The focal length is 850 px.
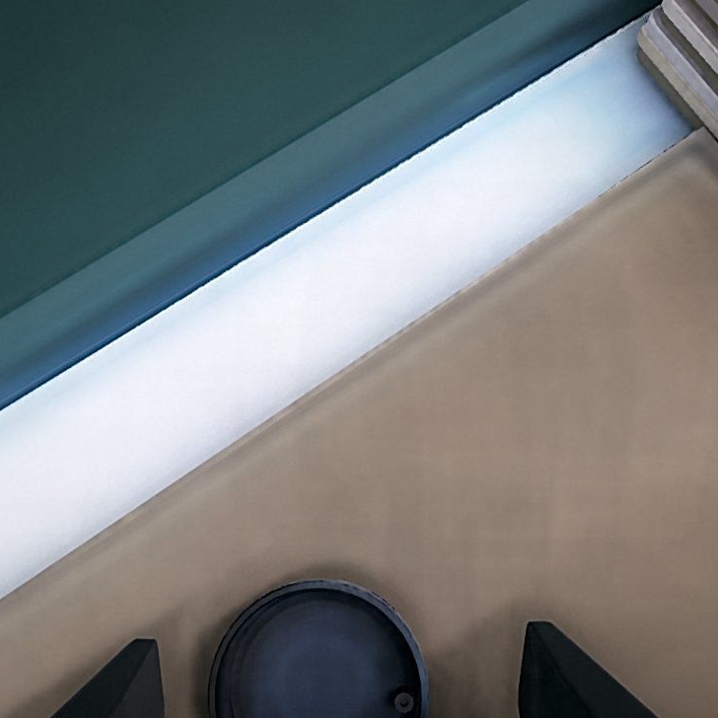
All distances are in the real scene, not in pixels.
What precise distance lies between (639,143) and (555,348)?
1.58 inches

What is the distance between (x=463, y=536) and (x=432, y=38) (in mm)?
92

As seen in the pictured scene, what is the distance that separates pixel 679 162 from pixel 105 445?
103 mm

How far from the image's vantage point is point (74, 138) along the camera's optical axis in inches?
6.18

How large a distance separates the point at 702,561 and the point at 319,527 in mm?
57

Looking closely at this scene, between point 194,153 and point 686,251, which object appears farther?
point 194,153

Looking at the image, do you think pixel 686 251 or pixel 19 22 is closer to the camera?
pixel 686 251

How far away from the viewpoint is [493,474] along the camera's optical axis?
12.8cm

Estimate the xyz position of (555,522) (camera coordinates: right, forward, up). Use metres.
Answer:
(0.029, 0.126, -0.024)

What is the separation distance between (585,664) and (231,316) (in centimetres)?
7.7

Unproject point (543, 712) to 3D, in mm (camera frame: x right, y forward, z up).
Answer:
(22, 98, -41)

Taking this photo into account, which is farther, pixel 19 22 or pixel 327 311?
pixel 19 22

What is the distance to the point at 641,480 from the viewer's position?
12.7cm

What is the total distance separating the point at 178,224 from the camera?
0.15m

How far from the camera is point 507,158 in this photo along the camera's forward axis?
14.3 cm

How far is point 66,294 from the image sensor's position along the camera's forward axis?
0.15 metres

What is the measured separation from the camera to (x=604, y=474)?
128 millimetres

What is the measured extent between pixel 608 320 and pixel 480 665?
0.06 m

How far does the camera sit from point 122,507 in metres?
0.13

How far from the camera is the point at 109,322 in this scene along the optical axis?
14.6 centimetres

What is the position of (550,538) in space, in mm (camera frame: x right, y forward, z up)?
(29, 126, -27)
